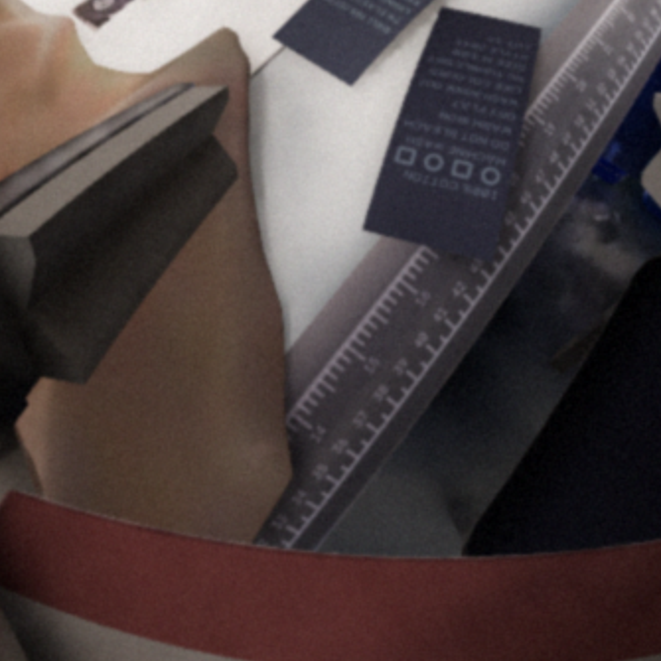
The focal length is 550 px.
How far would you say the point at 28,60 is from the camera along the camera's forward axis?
0.182 m

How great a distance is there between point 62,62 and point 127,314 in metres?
0.183

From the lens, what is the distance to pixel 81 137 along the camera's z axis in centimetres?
7.3

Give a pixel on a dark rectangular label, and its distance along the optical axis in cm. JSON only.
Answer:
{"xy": [454, 119], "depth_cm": 16.1}

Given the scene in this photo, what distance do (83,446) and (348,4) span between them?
17.6cm

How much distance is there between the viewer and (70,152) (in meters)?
0.067

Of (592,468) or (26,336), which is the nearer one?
(26,336)

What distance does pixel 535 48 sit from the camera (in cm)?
16.6

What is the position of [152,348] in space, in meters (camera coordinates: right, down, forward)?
(-0.052, 0.007, 0.156)

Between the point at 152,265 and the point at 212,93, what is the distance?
0.036 metres

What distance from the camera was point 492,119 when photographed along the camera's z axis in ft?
0.520

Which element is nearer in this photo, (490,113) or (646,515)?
(490,113)

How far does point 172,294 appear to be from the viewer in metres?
0.158

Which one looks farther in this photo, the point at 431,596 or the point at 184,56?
the point at 184,56

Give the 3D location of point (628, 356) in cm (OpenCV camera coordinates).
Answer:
(24.3, 3.0, 40.8)

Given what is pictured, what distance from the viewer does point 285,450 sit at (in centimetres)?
14.9

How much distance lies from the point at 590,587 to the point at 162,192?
0.268 feet

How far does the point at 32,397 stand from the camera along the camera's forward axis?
5.84 inches
